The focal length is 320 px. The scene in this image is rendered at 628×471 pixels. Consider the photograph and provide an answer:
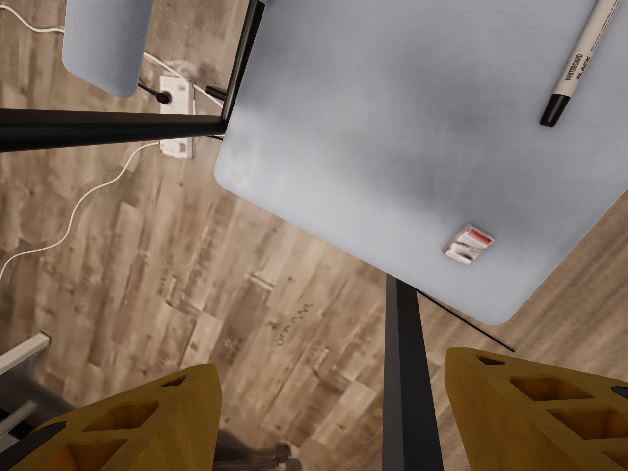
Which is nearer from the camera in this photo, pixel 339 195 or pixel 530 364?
pixel 530 364

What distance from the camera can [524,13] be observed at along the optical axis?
315 millimetres

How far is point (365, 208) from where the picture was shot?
1.362 feet

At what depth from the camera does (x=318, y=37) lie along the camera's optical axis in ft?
1.186

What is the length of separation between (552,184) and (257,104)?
359 mm

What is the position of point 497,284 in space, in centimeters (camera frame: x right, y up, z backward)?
(23.6, -6.3, -41.0)

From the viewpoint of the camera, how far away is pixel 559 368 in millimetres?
69

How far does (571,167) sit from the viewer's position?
1.146 ft

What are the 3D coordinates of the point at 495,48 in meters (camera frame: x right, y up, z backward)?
(0.188, 0.193, -0.329)

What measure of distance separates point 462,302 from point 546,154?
204 millimetres

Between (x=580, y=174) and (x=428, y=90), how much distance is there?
19.1 centimetres

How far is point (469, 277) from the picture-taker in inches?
16.33

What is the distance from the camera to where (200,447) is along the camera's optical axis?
7.5cm

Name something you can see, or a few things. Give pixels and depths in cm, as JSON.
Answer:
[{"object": "white marker", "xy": [583, 51], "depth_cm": 30.4}]

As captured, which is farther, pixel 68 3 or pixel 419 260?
pixel 419 260

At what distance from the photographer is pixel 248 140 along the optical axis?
41.9cm

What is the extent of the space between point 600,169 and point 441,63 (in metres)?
0.206

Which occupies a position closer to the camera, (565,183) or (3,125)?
(3,125)
